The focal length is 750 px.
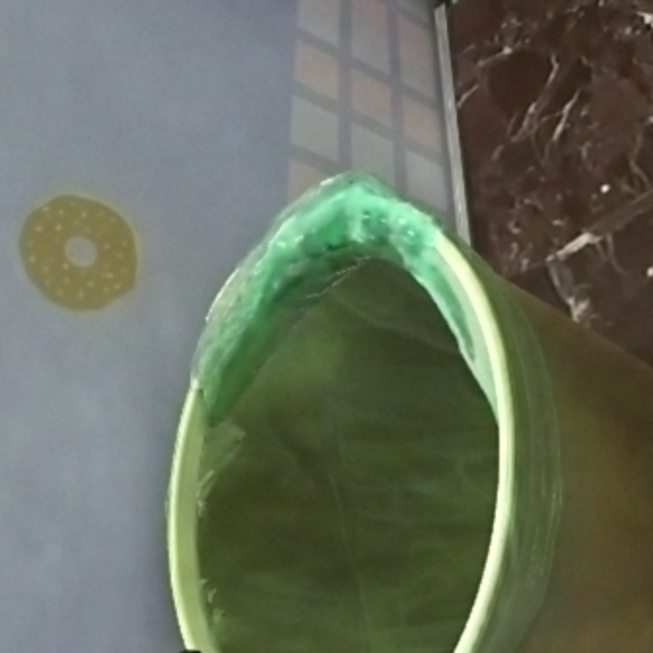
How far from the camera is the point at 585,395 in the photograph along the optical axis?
0.287 m

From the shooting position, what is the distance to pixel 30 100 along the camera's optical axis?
1.656ft

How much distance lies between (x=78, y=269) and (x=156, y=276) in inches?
2.29

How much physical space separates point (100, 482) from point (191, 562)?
7.7 centimetres

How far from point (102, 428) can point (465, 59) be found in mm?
560

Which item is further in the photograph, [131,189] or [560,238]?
[560,238]

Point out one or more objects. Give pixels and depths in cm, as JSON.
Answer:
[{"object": "beige trash bin", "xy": [381, 453], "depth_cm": 49.3}]

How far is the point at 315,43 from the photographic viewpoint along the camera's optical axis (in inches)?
28.64

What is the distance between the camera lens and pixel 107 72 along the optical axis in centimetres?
55.6

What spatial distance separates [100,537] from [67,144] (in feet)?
0.887

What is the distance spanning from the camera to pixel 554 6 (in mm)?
693

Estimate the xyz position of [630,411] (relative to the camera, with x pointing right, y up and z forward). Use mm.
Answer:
(134, -36, 312)

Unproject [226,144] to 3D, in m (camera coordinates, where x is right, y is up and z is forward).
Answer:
(-0.084, 0.149, 0.606)

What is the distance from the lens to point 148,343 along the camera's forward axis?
49.7 cm

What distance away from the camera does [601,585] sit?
10.79 inches

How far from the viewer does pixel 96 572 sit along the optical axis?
413 millimetres
